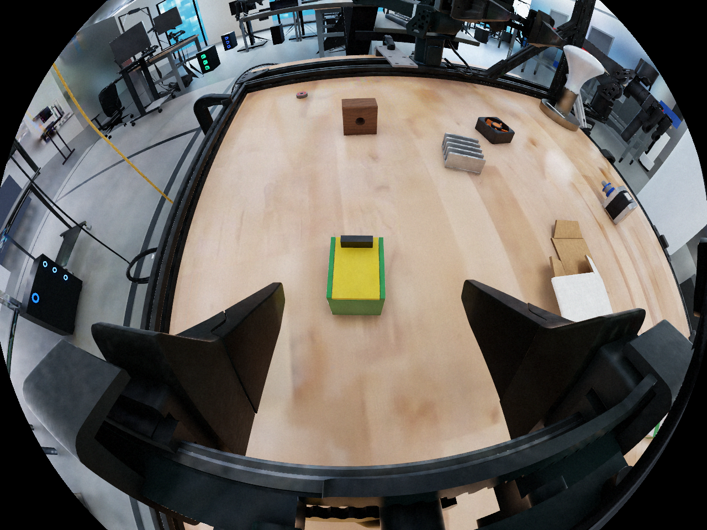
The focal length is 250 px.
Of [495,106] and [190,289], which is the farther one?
[495,106]

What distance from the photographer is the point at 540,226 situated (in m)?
0.21

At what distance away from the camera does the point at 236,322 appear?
6.8 cm

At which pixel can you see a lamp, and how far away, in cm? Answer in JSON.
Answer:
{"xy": [560, 110], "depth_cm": 32.2}

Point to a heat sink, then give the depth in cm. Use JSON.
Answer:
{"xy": [453, 153], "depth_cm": 22.3}

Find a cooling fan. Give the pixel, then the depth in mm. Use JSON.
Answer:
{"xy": [502, 133], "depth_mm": 254}

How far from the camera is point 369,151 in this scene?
0.26 m

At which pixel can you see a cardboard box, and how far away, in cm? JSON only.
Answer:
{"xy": [587, 300], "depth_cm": 14.1}

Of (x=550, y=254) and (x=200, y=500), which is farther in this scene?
(x=550, y=254)

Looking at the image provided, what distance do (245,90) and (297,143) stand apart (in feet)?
0.85

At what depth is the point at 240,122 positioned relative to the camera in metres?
0.31

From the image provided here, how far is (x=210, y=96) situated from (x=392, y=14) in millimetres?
896

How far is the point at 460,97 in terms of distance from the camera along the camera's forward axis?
33.9 centimetres

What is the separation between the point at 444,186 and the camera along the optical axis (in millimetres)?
231

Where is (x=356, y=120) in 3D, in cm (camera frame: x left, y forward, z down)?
(-0.4, 26.1, -17.1)

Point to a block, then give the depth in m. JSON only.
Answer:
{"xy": [354, 119], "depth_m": 0.252}

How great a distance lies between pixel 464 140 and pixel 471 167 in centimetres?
3.5

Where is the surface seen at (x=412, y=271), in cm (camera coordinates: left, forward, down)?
(-4.6, 18.8, 0.5)

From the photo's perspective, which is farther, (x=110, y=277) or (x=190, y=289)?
(x=110, y=277)

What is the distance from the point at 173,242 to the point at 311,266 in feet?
0.44

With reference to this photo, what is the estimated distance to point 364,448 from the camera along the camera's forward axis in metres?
0.13

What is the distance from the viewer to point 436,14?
25.1 centimetres

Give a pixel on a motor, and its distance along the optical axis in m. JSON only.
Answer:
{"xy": [617, 210], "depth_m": 0.198}
